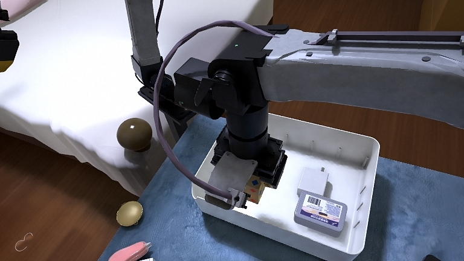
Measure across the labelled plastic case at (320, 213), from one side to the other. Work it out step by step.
Actual size ≈ 6.6 cm
Edge pixels: (315, 230), (326, 197)
Apparent size = √((326 − 315)² + (230 − 197)²) = 35 px
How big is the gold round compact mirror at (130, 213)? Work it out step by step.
Actual size ≈ 5.6 cm
Edge pixels: (116, 213), (141, 213)
Apparent size = 141 − 116 = 25 px
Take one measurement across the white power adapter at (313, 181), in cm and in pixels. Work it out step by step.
Actual size ≈ 5.5 cm
Edge pixels: (299, 181), (326, 182)
Apparent size = √((326 − 299)² + (182 − 181)²) = 27 px
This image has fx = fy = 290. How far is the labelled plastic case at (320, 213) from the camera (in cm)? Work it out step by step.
Depth = focal length × actual size / apparent size = 290 × 6.6 / 35 = 54.7 cm
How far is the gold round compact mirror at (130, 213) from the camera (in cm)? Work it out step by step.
Depth = focal length × actual size / apparent size = 290 × 5.6 / 25 = 65.0 cm
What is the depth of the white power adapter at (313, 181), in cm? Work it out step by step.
Depth = focal length × actual size / apparent size = 290 × 5.5 / 27 = 59.1 cm
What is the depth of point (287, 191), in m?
0.62
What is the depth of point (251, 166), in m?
0.41
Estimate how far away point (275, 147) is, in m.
0.44
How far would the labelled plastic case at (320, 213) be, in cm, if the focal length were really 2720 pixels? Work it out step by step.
Depth = focal length × actual size / apparent size = 2720 × 6.6 / 35 = 512.9 cm
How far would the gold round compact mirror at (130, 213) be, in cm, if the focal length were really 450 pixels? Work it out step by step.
Depth = focal length × actual size / apparent size = 450 × 5.6 / 25 = 100.8 cm
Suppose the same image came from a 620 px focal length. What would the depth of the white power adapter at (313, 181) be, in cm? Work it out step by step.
Depth = focal length × actual size / apparent size = 620 × 5.5 / 27 = 126.3 cm
